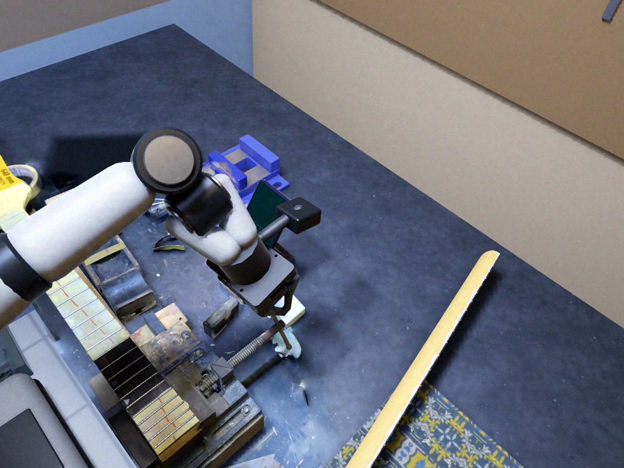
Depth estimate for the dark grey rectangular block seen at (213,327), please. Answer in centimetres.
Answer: 73.5 cm
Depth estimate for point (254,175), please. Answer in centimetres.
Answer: 96.2 cm
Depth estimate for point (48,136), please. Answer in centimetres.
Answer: 103.4 cm
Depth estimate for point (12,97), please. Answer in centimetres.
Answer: 111.2 cm
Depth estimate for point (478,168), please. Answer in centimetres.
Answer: 124.6 cm
